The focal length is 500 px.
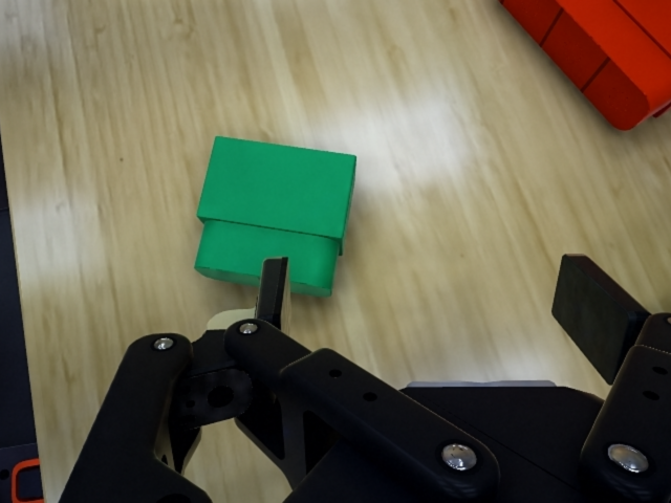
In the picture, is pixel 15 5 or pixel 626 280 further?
pixel 15 5

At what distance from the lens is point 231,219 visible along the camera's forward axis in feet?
0.680

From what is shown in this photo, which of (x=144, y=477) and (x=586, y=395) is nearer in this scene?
(x=144, y=477)

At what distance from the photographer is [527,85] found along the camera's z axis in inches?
10.12

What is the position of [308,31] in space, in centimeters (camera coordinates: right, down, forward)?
(-1.4, -11.7, 26.7)

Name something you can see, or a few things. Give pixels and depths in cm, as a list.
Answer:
- green block (300, 186): 21.1 cm

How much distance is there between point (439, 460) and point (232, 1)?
27.0 centimetres

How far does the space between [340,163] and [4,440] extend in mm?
266

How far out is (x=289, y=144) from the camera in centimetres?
25.0

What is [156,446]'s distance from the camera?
0.281 feet

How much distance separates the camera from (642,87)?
222 millimetres

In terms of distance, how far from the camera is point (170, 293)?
0.232m

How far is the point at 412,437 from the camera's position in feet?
0.256

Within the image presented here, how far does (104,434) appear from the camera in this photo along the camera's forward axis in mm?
84

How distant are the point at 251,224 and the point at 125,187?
8.2cm

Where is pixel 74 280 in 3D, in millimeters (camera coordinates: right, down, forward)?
(-124, 14, 234)

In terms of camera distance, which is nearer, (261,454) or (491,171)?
(261,454)

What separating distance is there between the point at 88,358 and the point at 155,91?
0.139m
